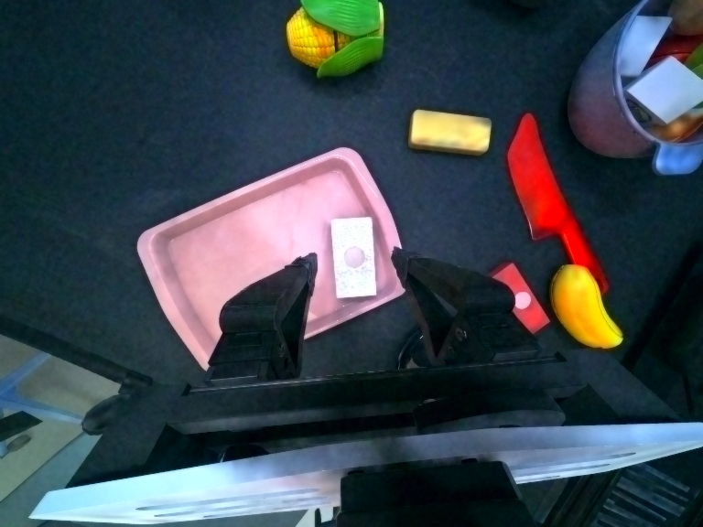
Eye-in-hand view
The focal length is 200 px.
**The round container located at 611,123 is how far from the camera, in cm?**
16.4 centimeters

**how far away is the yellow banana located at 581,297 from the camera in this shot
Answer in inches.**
7.5 inches

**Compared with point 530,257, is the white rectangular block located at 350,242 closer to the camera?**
yes

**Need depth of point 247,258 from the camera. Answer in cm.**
19.8 centimeters

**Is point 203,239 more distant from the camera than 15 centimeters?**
yes

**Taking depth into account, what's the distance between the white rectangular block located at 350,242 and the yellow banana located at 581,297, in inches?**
8.7 inches

